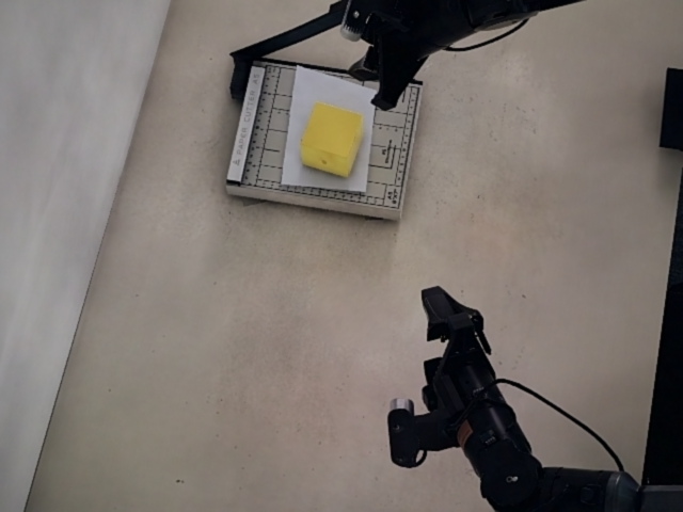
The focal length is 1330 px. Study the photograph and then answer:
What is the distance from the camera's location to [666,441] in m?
2.13

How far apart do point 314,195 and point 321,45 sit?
233 millimetres

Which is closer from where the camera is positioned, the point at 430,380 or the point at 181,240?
the point at 430,380

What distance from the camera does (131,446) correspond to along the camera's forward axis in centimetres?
156.8

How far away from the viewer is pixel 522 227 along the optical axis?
5.452 feet

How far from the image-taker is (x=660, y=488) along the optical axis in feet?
3.67

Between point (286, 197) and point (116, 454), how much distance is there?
1.231 ft

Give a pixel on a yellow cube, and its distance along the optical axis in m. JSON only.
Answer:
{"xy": [334, 143], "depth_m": 1.596}

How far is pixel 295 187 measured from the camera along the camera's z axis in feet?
5.39

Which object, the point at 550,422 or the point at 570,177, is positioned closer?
the point at 550,422

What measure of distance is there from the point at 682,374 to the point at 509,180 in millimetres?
666

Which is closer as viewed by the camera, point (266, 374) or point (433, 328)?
point (433, 328)

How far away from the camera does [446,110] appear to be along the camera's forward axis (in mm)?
1718

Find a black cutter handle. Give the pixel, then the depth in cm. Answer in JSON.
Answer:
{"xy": [304, 34], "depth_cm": 163.7}

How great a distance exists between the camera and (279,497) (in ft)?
5.07

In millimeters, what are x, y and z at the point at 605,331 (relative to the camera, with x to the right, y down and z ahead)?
(322, 92, 1615)

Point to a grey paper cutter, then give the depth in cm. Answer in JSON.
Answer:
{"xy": [258, 74], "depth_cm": 169.0}

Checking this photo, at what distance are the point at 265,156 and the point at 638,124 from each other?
48.4cm

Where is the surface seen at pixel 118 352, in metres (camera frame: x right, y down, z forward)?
(-0.270, 0.117, 1.607)

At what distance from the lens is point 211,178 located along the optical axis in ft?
5.53
